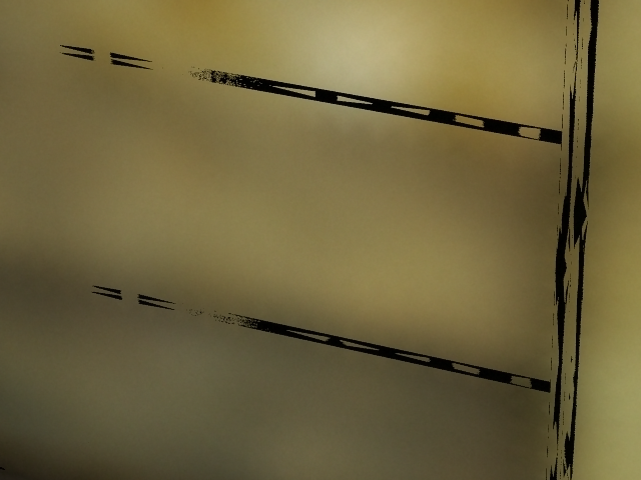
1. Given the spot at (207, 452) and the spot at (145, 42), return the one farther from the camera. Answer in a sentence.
Of the spot at (207, 452) and the spot at (145, 42), the more distant from the viewpoint is the spot at (207, 452).
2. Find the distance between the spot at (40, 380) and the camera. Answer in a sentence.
The distance between the lens and the spot at (40, 380) is 2.20 m.
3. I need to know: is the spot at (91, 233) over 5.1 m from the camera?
No.
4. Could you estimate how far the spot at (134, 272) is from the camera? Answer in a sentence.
The estimated depth of the spot at (134, 272) from the camera is 2.05 m.
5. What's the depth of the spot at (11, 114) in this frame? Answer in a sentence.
In this image, the depth of the spot at (11, 114) is roughly 1.99 m.
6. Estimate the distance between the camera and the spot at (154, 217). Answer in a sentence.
The estimated depth of the spot at (154, 217) from the camera is 2.00 m.
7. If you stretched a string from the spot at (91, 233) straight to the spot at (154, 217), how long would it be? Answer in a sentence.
The spot at (91, 233) and the spot at (154, 217) sit about 0.08 m from each other.
